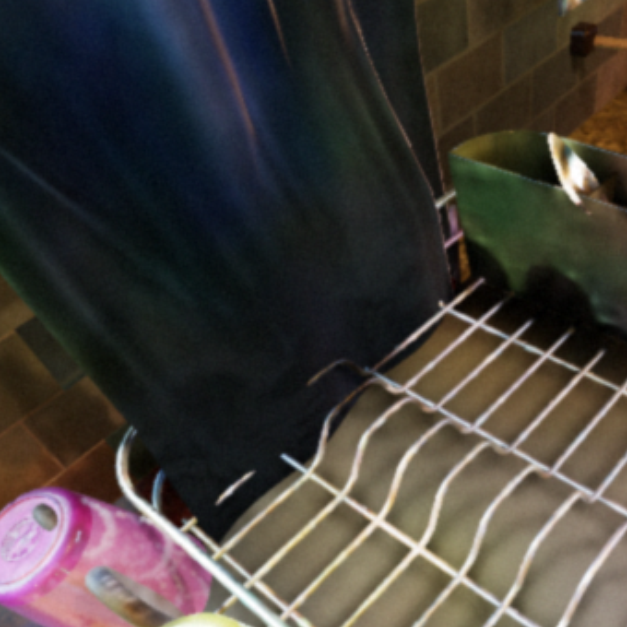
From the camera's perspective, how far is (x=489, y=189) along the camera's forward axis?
1.437ft

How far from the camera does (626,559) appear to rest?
30.7cm

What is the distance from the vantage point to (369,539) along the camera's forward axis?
36.8 cm

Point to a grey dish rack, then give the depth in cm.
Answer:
[615,556], 31.1 cm

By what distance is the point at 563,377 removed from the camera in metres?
0.424

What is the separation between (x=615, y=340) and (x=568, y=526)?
5.89 inches

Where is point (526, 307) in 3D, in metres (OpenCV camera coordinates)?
(0.171, -0.005, 0.490)

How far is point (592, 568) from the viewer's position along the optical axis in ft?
0.853

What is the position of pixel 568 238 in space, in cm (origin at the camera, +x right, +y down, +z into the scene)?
(16.9, -4.9, 40.5)

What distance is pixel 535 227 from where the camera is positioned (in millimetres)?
424

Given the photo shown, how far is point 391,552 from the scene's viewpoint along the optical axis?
357mm

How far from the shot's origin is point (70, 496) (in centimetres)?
30.9
